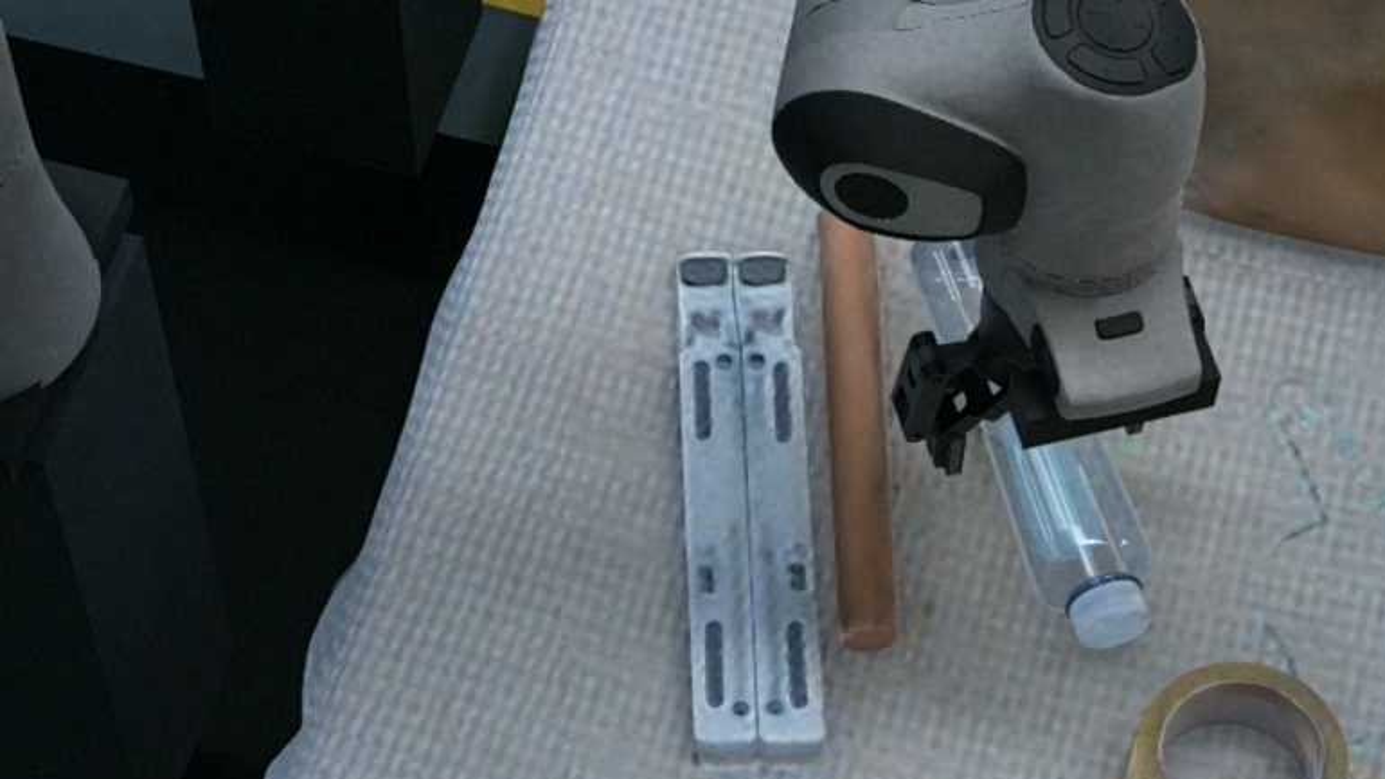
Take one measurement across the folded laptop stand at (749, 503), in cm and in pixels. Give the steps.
True span ~ 6.2 cm
Opposite edges: (683, 506), (811, 501)
Span in pixels = sqrt((811 - 683)**2 + (506 - 501)**2) = 128 px
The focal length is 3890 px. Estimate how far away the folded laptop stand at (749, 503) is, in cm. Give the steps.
Depth = focal length * true span / span in pixels = 3890 * 6.2 / 128 = 188.4 cm
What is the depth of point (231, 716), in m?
2.480
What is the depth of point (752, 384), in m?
1.931
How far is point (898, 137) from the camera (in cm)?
160.5
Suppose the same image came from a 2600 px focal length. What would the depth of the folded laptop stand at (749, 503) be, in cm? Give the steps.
Depth = focal length * true span / span in pixels = 2600 * 6.2 / 128 = 125.9 cm
